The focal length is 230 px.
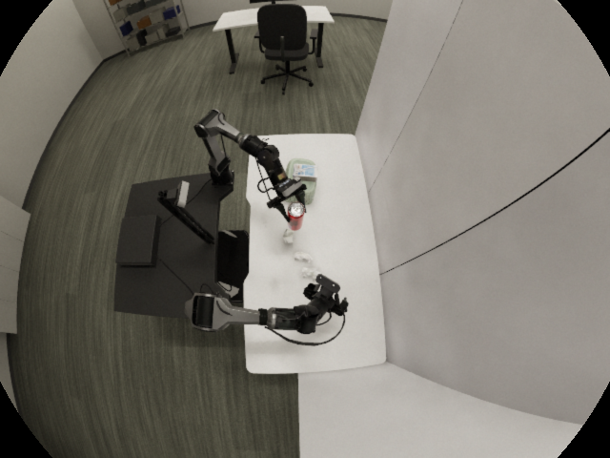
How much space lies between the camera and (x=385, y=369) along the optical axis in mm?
751

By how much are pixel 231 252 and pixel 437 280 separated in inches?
54.82

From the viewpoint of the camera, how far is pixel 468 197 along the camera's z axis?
41.1cm

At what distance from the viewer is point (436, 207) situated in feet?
1.786

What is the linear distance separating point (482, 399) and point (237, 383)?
1620 mm

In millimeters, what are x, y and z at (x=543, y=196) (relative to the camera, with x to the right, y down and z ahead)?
(354, -49, 216)

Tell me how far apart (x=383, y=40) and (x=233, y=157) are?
171.1 cm

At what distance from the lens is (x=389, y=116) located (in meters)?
0.780

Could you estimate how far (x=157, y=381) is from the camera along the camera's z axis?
136.9 cm

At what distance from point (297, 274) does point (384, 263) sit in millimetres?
370

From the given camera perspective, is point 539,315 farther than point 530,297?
No

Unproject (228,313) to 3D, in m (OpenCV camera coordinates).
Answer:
(-0.181, 0.199, 0.509)

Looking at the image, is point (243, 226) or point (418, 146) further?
point (243, 226)

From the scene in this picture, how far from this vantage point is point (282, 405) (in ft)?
4.533

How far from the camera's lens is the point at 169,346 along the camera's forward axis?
1.484m

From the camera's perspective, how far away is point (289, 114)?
7.492 feet

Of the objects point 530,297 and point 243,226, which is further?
point 243,226
